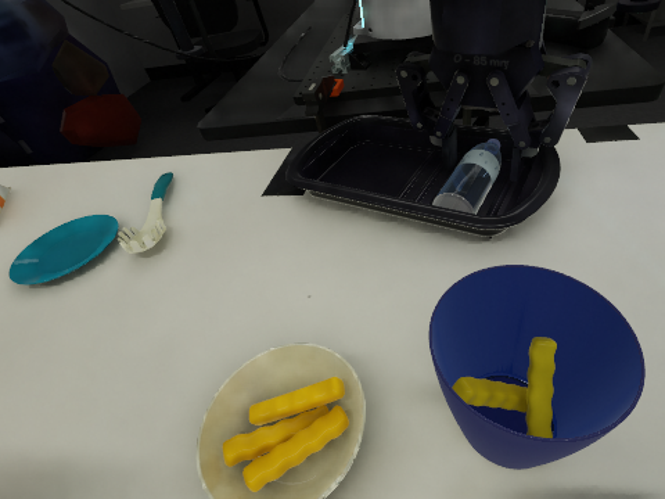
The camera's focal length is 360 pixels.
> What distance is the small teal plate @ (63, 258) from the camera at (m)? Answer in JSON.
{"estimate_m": 0.394}
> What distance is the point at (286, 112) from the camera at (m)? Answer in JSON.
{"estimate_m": 0.516}
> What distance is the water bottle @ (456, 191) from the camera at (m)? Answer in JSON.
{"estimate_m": 0.276}
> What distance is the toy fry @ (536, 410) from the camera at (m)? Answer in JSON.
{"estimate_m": 0.164}
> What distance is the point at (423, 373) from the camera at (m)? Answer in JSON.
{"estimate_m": 0.217}
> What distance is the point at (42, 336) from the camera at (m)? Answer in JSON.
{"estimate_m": 0.321}
